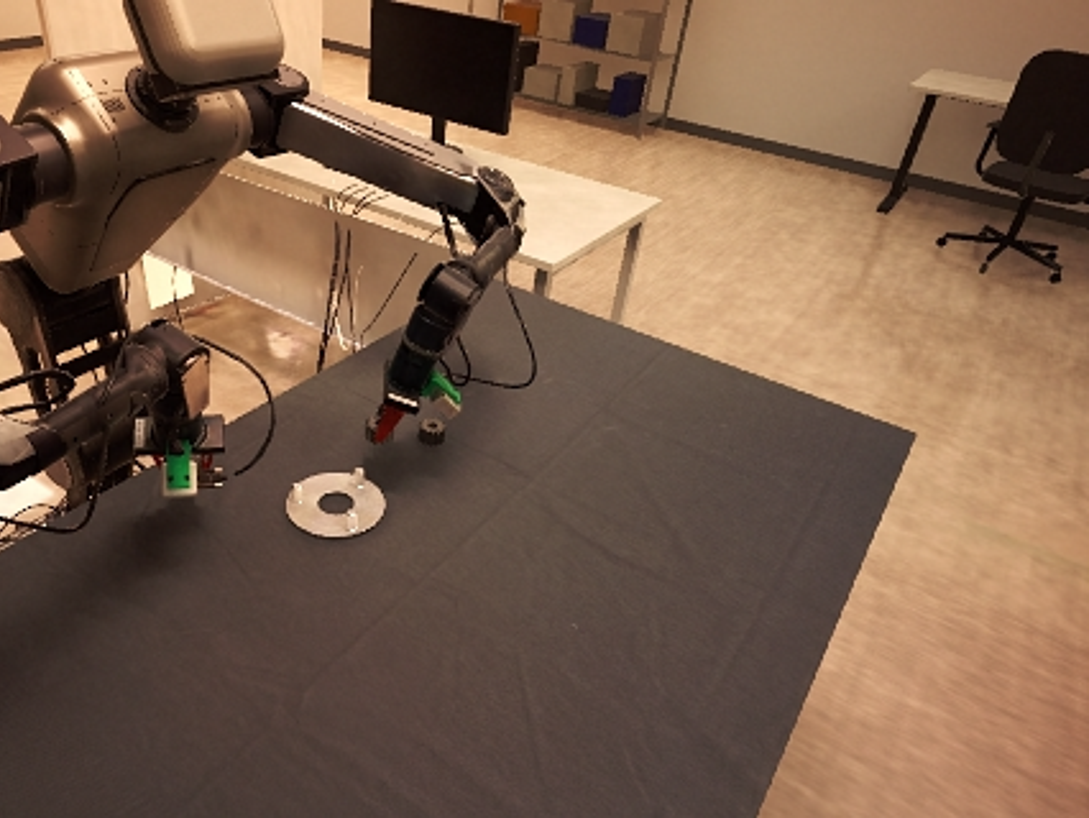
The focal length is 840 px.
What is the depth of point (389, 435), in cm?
121.3
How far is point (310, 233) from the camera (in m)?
2.475
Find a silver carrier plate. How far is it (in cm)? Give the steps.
Position in the image: (328, 484)
Endpoints: (286, 514), (383, 499)
Size in pixels = sqrt((383 - 286)^2 + (514 - 499)^2) = 98 px
True size ≈ 13.6 cm
Distance = focal length * true size / size in pixels = 840 * 13.6 / 98 = 116.6 cm
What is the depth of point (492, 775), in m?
0.849
